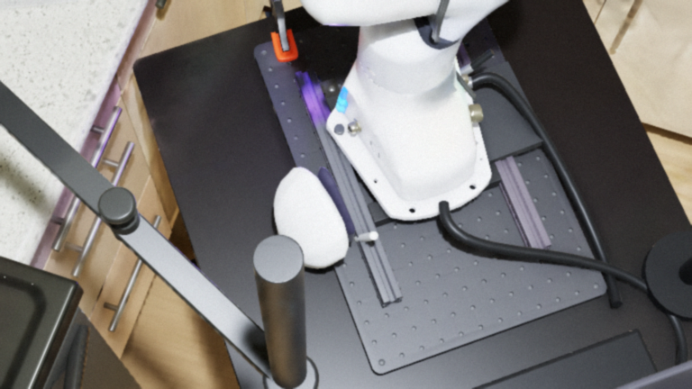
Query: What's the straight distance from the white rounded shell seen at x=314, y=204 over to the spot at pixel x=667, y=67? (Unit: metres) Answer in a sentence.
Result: The white rounded shell seen at x=314, y=204 and the spot at pixel x=667, y=67 are 0.96 m apart.
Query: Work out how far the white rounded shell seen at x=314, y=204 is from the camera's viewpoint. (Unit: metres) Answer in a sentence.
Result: The picture puts the white rounded shell seen at x=314, y=204 at a depth of 1.28 m.
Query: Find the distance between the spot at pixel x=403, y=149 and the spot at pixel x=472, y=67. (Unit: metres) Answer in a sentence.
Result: The straight-line distance between the spot at pixel x=403, y=149 and the spot at pixel x=472, y=67 is 0.14 m.
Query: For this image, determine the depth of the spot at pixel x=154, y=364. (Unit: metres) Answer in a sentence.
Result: From the lens, the spot at pixel x=154, y=364 is about 2.13 m away.
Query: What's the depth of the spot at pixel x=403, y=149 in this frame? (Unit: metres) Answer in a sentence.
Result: The depth of the spot at pixel x=403, y=149 is 1.31 m.
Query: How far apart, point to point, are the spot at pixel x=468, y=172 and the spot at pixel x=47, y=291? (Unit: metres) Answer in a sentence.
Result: The vector from the spot at pixel x=468, y=172 to the spot at pixel x=47, y=291 has a length of 0.50 m.
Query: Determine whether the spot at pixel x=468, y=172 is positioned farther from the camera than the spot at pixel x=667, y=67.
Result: nope
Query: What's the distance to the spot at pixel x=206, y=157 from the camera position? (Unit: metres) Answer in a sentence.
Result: Looking through the camera, the spot at pixel x=206, y=157 is about 1.43 m away.
